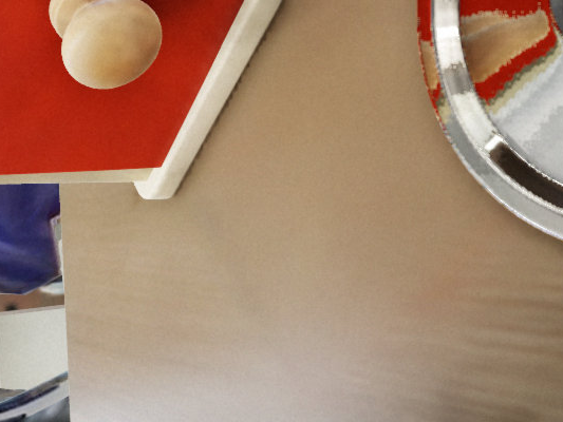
I'd like to know which is nearer the camera: the spot at pixel (73, 362) or the spot at pixel (280, 289).
The spot at pixel (280, 289).
Straight-line distance, the spot at pixel (280, 289) to the spot at pixel (217, 4), in inches?
3.1 in.
Checking: how far is the spot at pixel (2, 138) from my camera right now, in inches?
7.7 in.
Estimate the distance from the camera to the spot at pixel (217, 4). I need it in inches.
7.8 in.
How much farther from the viewer is the spot at pixel (242, 60) than the spot at pixel (411, 24), in inches?
1.7 in.
What distance separates the spot at pixel (95, 363) from the camera, in inches?
11.9 in.
How far is the spot at pixel (95, 363) to the spot at pixel (411, 24), in inches?
7.7 in.
